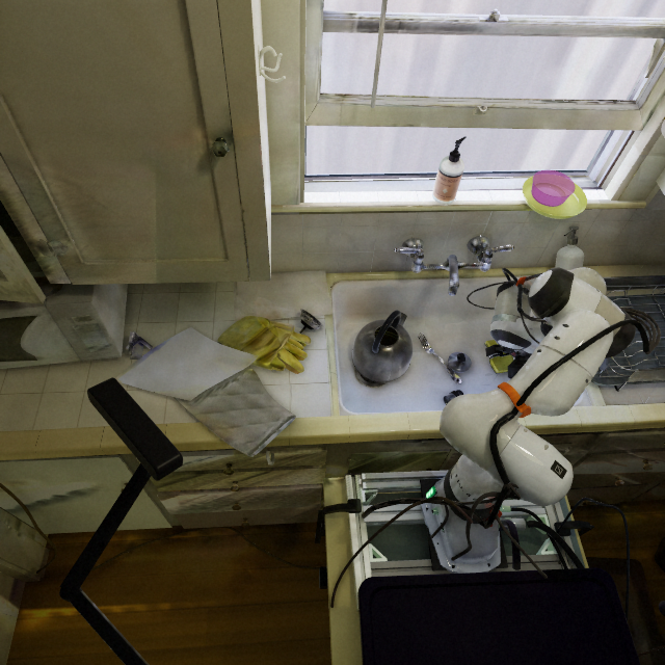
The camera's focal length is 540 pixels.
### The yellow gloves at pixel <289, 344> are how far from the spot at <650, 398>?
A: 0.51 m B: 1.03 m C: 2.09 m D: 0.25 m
B

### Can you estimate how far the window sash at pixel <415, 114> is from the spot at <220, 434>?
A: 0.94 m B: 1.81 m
A

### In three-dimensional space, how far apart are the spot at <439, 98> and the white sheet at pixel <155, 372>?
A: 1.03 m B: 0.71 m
A

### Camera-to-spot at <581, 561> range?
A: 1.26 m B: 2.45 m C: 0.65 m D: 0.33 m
A

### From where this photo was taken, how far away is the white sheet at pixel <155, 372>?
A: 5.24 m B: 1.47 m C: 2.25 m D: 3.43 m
B

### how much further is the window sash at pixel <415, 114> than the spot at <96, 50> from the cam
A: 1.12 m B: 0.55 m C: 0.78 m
B

